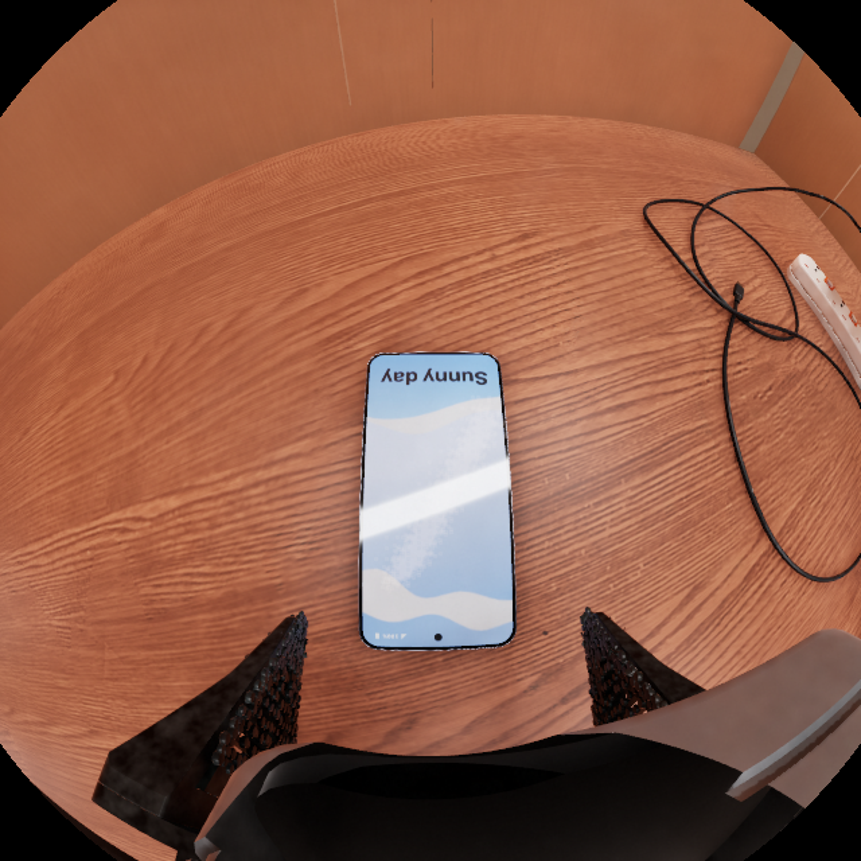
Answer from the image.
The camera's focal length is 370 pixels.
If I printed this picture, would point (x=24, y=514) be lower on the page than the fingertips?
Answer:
No.
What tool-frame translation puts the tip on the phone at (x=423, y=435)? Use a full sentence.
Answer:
Getting the fingertips onto the phone requires moving 0.4 in left, 0.8 in up and 4.0 in forward.
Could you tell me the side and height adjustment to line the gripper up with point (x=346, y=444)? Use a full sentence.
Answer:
Pointing the fingers straight at point (x=346, y=444) calls for a shift of 2.0 in left and 0.5 in up.
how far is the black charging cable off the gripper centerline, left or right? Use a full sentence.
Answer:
The side-to-side move that centers the gripper on the black charging cable is 8.2 in right.
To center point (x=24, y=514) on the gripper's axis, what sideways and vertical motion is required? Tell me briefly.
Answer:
Shift 14.7 in left and 1.6 in down.
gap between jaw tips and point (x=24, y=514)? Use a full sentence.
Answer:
The Euclidean distance from the gripper fingertips to point (x=24, y=514) is 15.0 in.
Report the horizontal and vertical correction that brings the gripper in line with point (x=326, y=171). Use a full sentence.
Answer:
The alignment correction needed for point (x=326, y=171) in the gripper frame is 4.4 in left and 8.4 in up.
